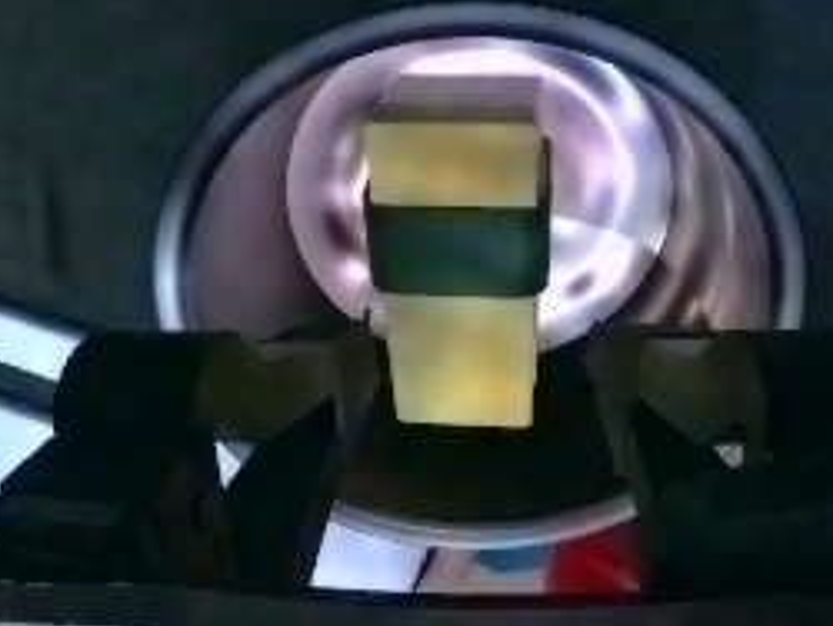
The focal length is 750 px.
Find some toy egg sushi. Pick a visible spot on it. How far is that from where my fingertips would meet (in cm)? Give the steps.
Where the fingertips would meet: at (480, 350), depth ≈ 15.3 cm
Toy egg sushi: at (454, 271), depth ≈ 14.2 cm
Ahead = object depth - fingertip depth = 14.2 - 15.3 = -1.1 cm
Right of the fingertips ≈ -0.5 cm
Down from the fingertips ≈ -1.7 cm
Distance = √(ahead² + right² + down²) = √((-1.1)² + (-0.5)² + (-1.7)²) = 2.1 cm
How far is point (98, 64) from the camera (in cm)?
16.4
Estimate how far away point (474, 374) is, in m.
0.158
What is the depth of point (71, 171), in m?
0.177
